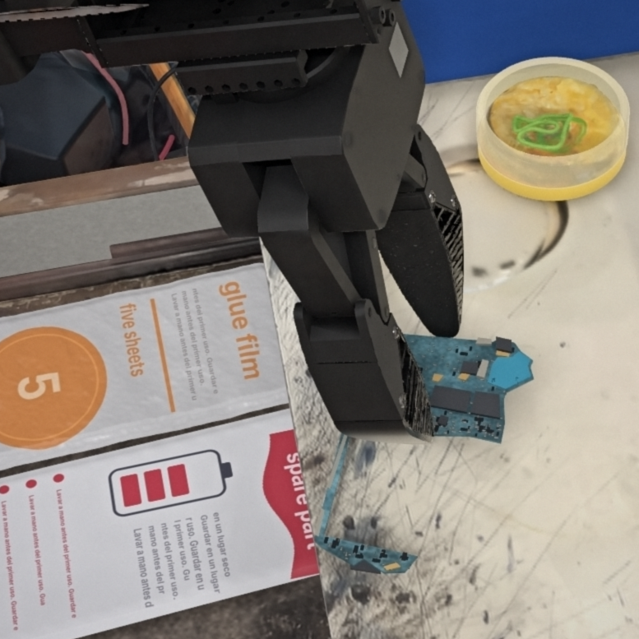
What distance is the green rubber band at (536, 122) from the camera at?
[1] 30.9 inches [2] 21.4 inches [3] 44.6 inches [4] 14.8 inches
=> [1]
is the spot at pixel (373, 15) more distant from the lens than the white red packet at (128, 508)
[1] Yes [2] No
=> [2]
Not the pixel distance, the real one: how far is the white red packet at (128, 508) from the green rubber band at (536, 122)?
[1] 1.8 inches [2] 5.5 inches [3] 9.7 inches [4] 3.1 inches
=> [3]
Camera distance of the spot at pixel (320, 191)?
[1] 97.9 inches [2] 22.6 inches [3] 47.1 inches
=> [2]
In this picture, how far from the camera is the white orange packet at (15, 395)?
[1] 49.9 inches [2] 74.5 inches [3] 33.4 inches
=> [3]
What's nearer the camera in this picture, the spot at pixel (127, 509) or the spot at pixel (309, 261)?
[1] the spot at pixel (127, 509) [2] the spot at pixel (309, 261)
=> [2]
